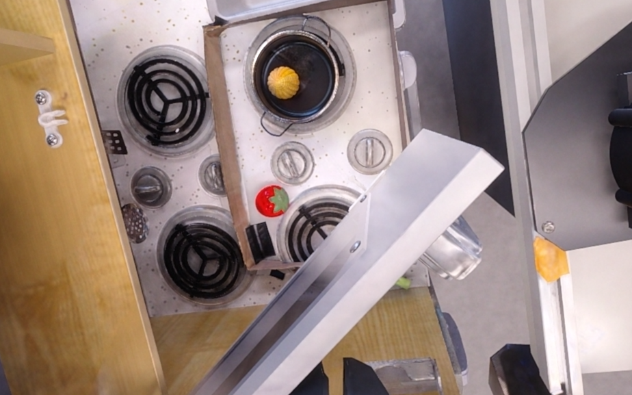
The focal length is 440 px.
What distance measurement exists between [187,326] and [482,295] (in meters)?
0.856

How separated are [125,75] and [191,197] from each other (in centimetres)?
16.8

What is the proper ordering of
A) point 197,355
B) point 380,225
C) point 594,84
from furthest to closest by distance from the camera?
point 197,355
point 594,84
point 380,225

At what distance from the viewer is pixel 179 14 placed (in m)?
0.522

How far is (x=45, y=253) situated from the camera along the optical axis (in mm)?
335

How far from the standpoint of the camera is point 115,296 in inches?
13.14

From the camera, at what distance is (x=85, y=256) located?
33.1cm

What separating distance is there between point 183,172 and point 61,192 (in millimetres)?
238

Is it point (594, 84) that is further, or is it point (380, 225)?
point (594, 84)

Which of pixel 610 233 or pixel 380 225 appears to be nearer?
pixel 380 225

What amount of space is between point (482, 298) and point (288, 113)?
0.882 meters

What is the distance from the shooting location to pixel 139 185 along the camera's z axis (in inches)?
22.01

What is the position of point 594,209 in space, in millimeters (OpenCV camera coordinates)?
(159, 7, 248)

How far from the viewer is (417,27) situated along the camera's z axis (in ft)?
3.441

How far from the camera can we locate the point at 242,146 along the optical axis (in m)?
0.543

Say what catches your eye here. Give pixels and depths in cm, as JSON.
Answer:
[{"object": "dial", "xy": [364, 154], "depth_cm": 51.3}, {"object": "silver skimmer", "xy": [137, 211], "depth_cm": 50.5}, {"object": "grey microwave door", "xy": [375, 243], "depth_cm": 15.0}, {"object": "metal pot", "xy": [280, 51], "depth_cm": 49.6}]

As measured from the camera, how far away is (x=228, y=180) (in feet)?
1.698

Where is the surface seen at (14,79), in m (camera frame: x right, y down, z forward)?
(-0.215, -0.084, 0.313)
